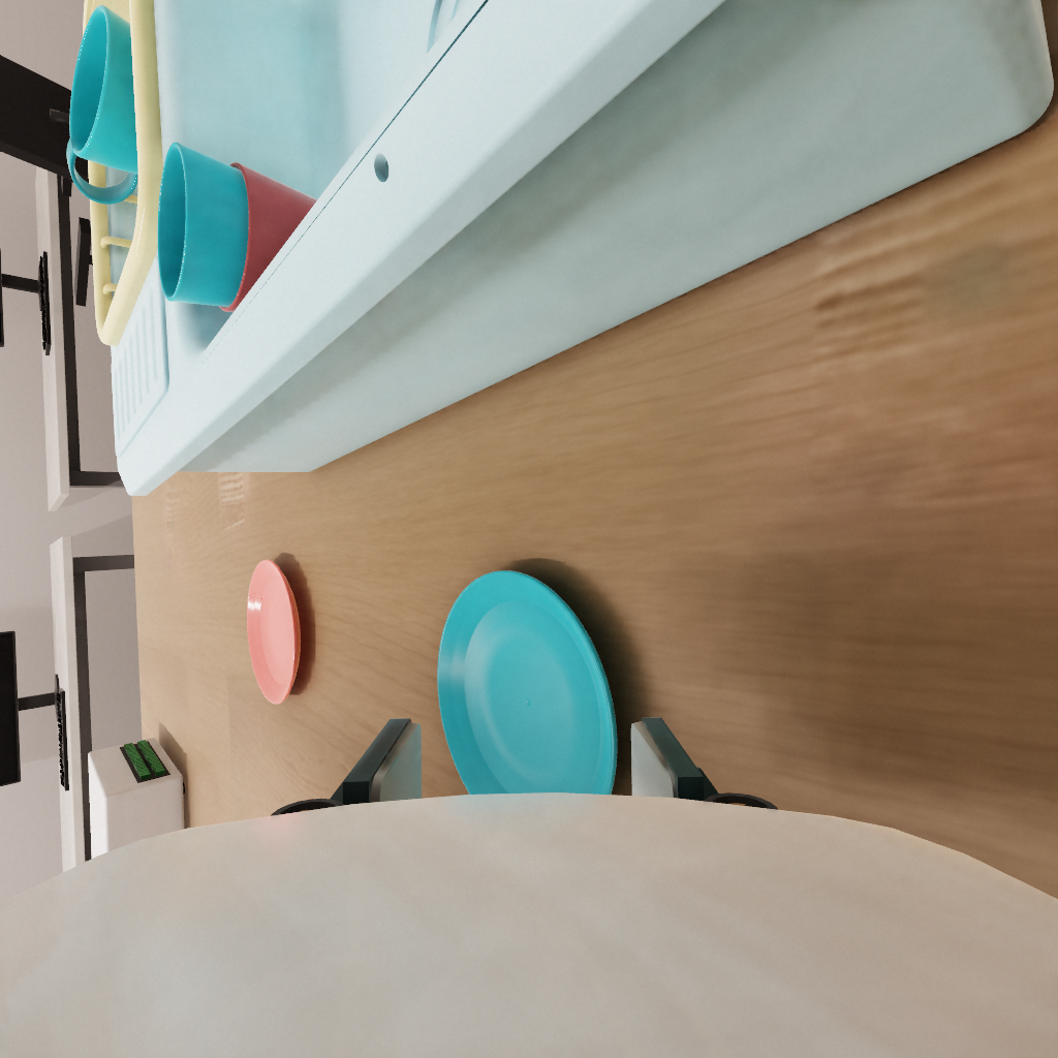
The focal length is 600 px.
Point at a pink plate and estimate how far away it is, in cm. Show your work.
Location: (263, 630)
Edge pixels: (273, 561), (273, 703)
Size in pixels = 703 − 561 = 142 px
True size ≈ 9.9 cm
Depth = focal length × true size / size in pixels = 600 × 9.9 / 142 = 41.8 cm
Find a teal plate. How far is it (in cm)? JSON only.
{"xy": [503, 684], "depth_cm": 23.3}
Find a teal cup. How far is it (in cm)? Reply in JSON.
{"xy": [212, 195], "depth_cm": 15.8}
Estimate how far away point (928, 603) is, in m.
0.128
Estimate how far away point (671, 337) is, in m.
0.174
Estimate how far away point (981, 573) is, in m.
0.121
